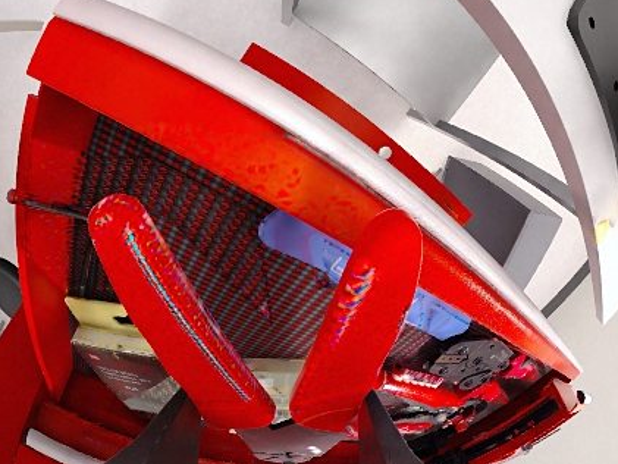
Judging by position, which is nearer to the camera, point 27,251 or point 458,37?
point 27,251

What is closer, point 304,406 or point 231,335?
point 304,406

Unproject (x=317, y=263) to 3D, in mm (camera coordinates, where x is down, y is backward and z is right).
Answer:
(11, -103, 3)

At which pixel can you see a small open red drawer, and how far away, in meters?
(540, 419), 0.149 meters

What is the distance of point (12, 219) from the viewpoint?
938mm

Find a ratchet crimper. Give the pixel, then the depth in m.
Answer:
[449,361], 0.146 m

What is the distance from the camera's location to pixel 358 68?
84.4 centimetres

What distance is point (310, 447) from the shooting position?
0.10 meters

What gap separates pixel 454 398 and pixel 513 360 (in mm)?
58

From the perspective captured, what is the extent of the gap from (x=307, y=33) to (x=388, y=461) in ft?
3.29

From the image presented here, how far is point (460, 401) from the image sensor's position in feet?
0.60

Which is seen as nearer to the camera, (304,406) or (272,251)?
(304,406)

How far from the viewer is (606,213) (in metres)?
0.12

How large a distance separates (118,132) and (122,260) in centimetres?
6.2

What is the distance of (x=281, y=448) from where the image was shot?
0.10 metres

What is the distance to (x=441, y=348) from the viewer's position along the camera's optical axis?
144 mm

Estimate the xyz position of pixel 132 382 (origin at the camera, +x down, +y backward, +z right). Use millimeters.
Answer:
(85, -123, -99)

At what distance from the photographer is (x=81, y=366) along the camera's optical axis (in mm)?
146

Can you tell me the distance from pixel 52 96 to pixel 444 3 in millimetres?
907
